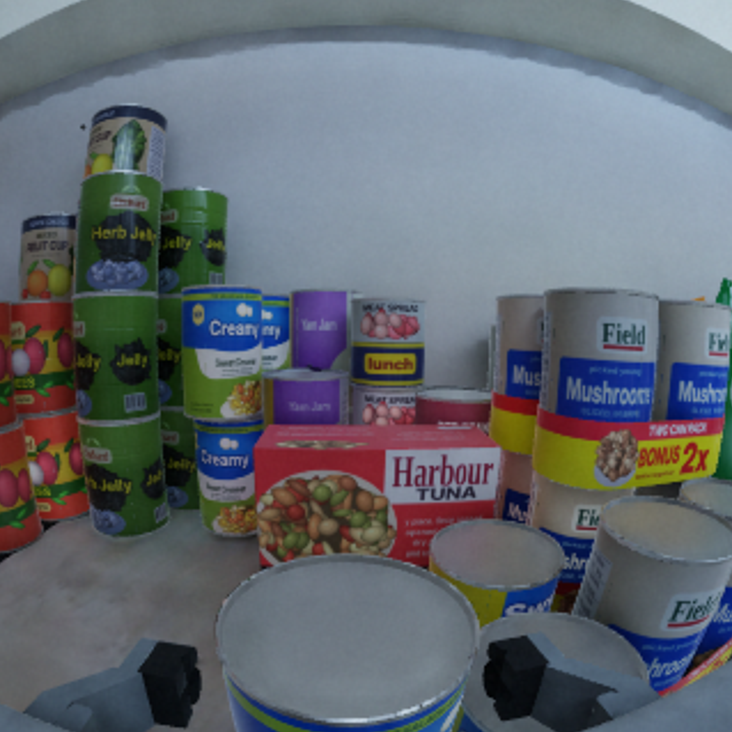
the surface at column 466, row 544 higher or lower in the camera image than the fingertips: higher
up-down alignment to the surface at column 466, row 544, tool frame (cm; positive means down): 1.3
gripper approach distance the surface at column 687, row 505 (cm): 6.0
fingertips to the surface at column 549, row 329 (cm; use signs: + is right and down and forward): 12.4, -10.7, 12.2
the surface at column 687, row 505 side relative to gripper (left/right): right
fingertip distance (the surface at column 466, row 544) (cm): 14.0
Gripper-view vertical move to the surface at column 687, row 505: up
